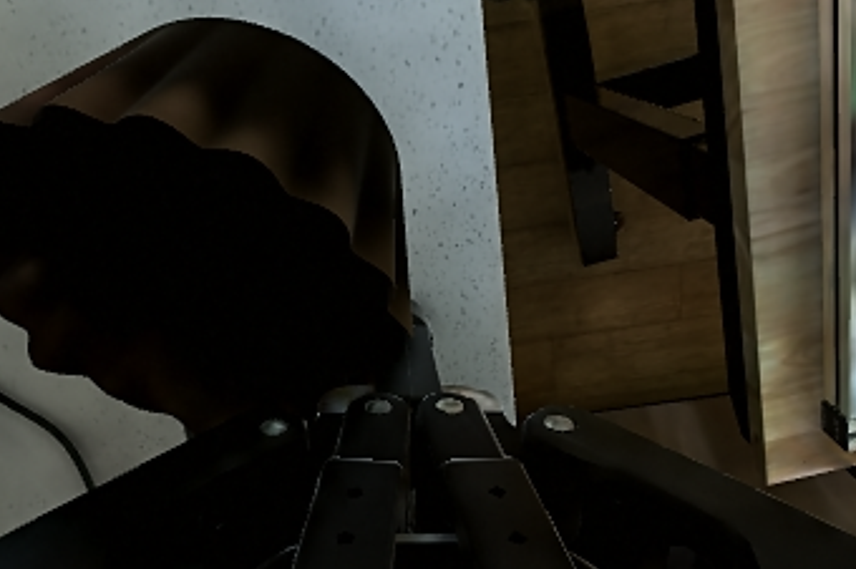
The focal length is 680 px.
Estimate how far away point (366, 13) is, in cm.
43.6
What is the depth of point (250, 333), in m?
0.228
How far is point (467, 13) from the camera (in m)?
0.438
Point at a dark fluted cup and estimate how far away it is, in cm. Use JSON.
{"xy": [119, 185], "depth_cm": 21.9}
